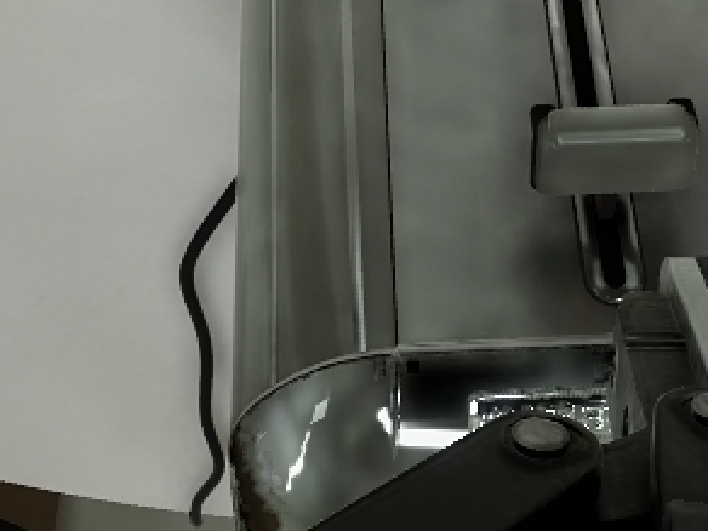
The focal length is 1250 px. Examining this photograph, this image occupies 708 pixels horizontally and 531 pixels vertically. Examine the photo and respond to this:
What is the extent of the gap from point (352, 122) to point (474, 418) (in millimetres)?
64

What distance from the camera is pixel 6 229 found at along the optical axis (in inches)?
18.42

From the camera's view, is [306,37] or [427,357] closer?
[427,357]

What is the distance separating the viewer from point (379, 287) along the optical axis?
0.228 meters

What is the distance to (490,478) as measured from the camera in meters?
0.111

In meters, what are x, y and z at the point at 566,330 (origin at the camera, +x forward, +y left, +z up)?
(0.221, -0.037, -0.011)

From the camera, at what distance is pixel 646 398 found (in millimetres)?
134

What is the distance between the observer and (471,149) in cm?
24.1

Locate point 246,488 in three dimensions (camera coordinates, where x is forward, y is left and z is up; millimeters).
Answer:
(241, 20, -41)

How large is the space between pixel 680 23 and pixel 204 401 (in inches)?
13.52

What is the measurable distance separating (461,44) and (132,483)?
43.7cm

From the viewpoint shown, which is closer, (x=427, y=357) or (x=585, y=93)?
(x=427, y=357)

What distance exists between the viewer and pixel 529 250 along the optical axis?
9.03 inches

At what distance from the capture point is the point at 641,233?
23.0cm

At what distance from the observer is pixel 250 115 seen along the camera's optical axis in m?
0.270

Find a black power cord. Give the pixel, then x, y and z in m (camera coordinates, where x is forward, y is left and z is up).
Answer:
(209,432), at (0.569, 0.063, -0.073)

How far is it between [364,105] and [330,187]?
0.063 feet
